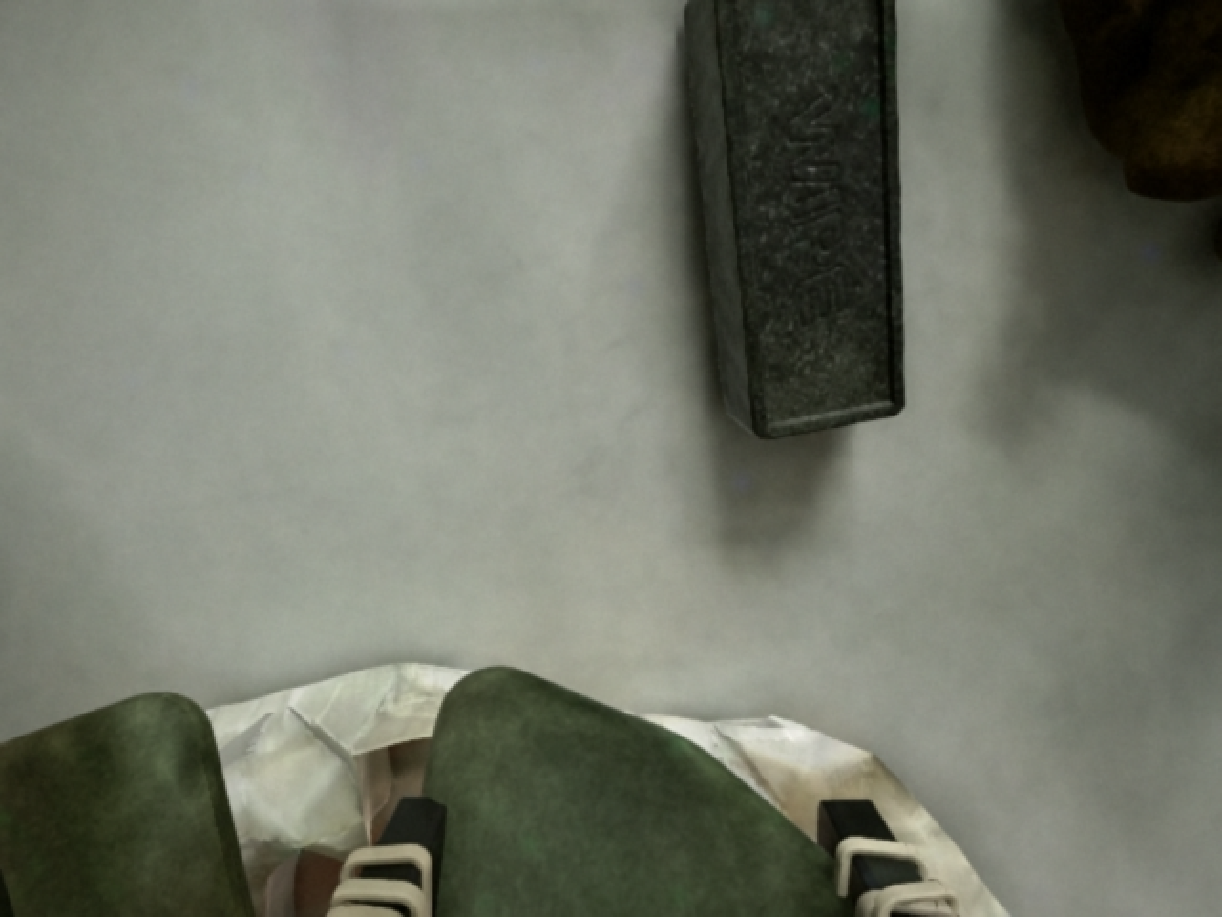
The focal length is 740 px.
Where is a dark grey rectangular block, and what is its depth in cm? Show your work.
Position in the image: (808, 188)
Opposite edges: (704, 221), (901, 216)
Size in pixels = √((901 − 704)² + (221 − 216)²) = 197 px
True size ≈ 5.5 cm
Depth = focal length × true size ÷ size in pixels = 740 × 5.5 ÷ 197 = 20.7 cm
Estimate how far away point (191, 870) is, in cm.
11.2
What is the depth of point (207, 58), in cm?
19.9
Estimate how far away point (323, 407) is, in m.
0.230
